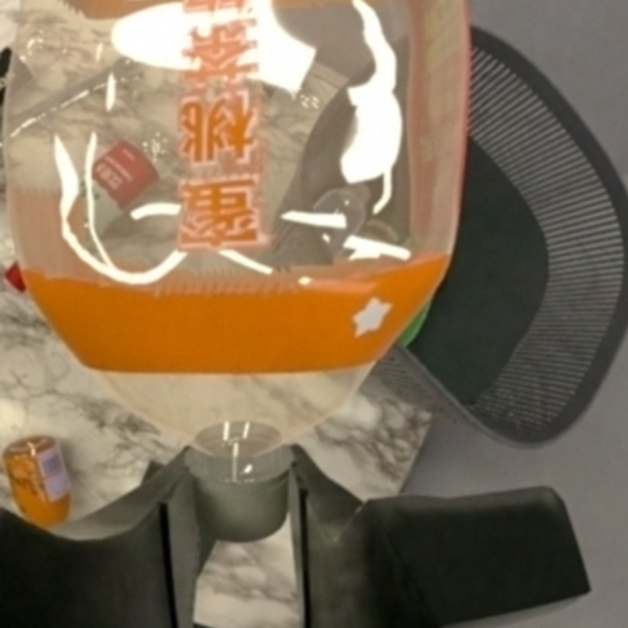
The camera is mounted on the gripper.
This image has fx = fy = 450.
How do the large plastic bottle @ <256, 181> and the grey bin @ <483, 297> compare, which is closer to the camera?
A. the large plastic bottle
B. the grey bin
A
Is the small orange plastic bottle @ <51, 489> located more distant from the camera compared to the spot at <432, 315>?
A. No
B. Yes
A
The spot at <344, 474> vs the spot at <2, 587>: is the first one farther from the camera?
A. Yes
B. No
A
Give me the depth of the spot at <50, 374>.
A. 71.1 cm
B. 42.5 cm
B
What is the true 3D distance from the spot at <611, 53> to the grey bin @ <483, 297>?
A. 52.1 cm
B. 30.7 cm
B
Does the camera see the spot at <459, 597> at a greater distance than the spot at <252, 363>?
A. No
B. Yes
A
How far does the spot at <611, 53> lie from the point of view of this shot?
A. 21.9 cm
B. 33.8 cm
B
